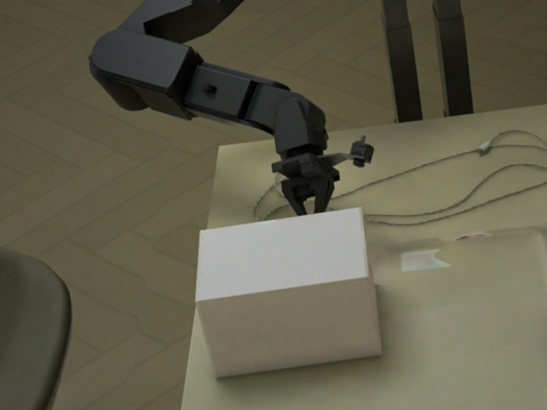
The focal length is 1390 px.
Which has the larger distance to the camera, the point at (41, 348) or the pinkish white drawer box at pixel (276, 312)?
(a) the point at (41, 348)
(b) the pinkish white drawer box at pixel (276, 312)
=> a
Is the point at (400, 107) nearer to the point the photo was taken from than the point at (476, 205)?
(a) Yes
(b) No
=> b
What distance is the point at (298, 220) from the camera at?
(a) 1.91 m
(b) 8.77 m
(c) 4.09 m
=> a
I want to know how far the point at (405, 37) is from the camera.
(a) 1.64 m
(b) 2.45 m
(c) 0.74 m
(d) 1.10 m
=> b
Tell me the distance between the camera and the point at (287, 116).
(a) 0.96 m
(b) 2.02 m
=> b
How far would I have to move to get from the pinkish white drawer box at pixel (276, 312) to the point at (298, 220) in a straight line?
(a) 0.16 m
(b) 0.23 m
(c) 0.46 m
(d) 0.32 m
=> a
